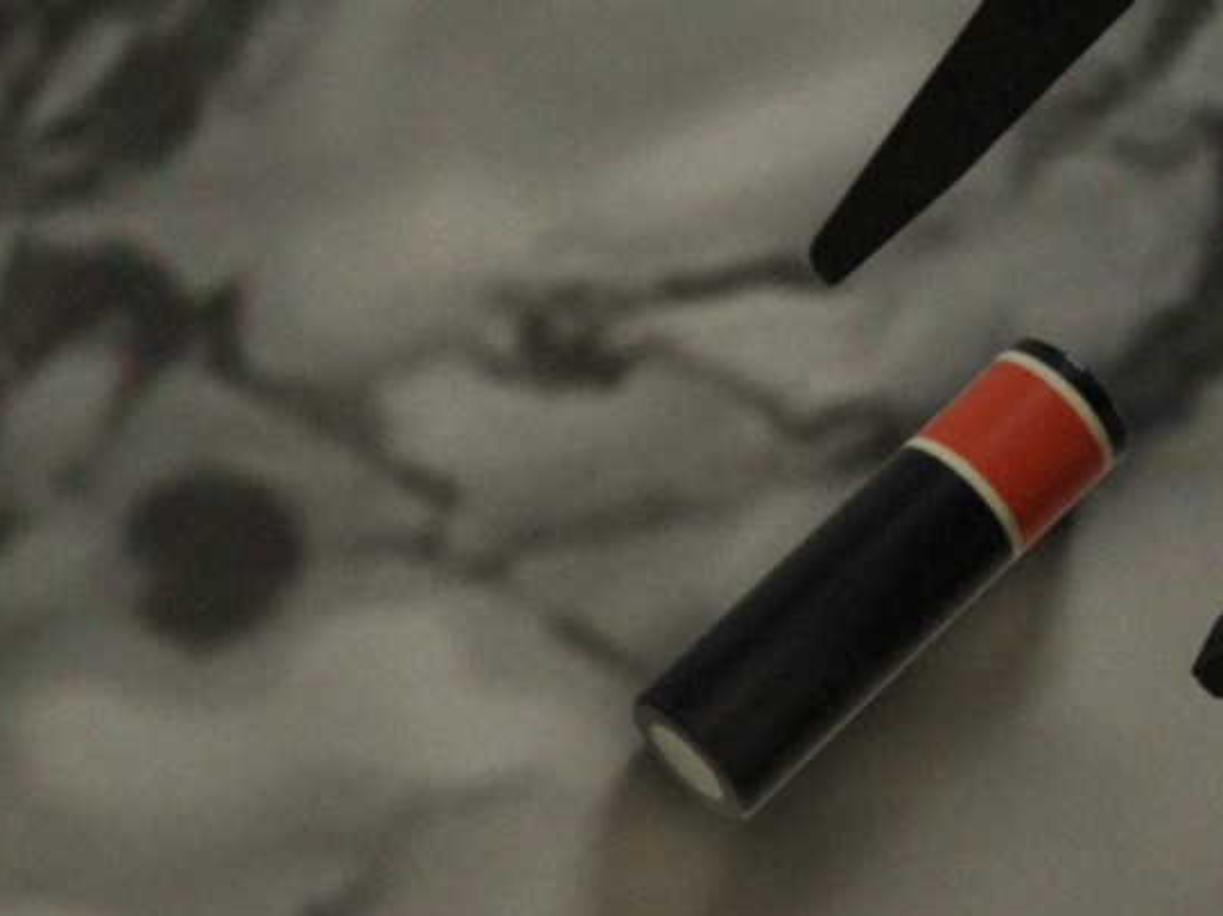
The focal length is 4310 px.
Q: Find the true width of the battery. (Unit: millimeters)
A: About 14 mm across.
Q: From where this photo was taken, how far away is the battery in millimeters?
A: Its depth is about 362 mm.
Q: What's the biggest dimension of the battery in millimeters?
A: That's around 50 mm.
